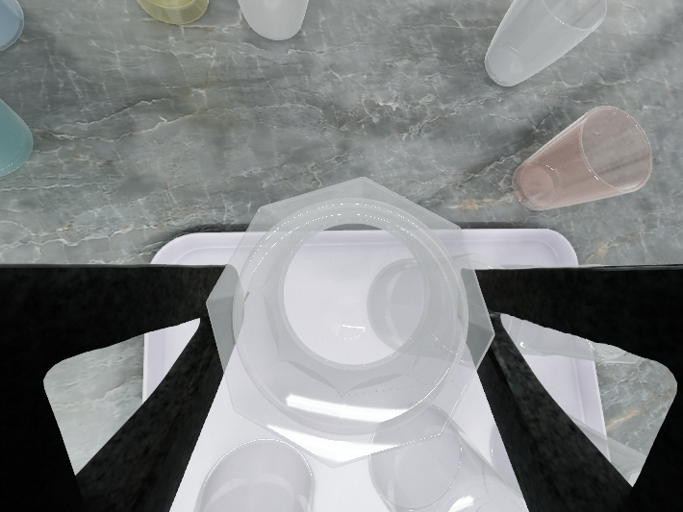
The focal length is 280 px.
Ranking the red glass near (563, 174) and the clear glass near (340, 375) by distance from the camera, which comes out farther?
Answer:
red glass
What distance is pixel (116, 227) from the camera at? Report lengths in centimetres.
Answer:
21.7
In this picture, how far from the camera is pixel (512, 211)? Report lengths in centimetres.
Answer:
28.0
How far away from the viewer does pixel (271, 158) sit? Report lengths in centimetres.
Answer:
24.5
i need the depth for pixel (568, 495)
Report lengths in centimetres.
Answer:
4.7
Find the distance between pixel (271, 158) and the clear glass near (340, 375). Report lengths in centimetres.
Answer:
22.2
